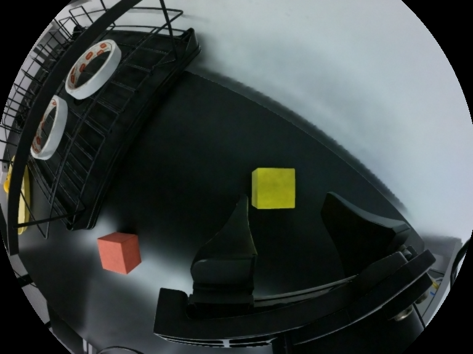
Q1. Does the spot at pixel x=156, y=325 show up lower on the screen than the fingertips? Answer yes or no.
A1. Yes.

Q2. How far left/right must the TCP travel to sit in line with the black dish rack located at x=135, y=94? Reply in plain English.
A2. Lining my fingers up with the black dish rack takes a sideways move of 15.8 centimetres left.

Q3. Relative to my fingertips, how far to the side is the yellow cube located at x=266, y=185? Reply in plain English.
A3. The lateral move that lines the hand up with the yellow cube located at x=266, y=185 is 1.2 centimetres left.

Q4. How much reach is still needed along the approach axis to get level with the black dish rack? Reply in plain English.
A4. Looking down the gripper's axis, the fingertips are behind the black dish rack by 9.5 centimetres.

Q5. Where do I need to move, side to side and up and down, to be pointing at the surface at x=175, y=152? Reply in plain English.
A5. The planar move that aligns the end effector with the surface at x=175, y=152 is 10.1 centimetres left and 2.2 centimetres up.

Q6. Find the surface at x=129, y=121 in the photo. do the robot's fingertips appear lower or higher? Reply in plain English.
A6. In the photo, the robot's fingertips appear lower than the surface at x=129, y=121.

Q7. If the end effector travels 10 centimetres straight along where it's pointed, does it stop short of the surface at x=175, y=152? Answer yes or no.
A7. no

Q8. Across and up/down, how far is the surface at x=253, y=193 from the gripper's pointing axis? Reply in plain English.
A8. Aligning the claw with the surface at x=253, y=193 in the gripper frame takes 2.0 centimetres left and 1.2 centimetres down.

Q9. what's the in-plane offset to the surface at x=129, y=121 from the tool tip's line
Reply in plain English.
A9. You point straight at the surface at x=129, y=121 after moving 16.0 centimetres left and 6.1 centimetres up.

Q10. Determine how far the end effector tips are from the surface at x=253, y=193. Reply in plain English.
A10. The gap from the gripper tips to the surface at x=253, y=193 is around 4.2 centimetres.

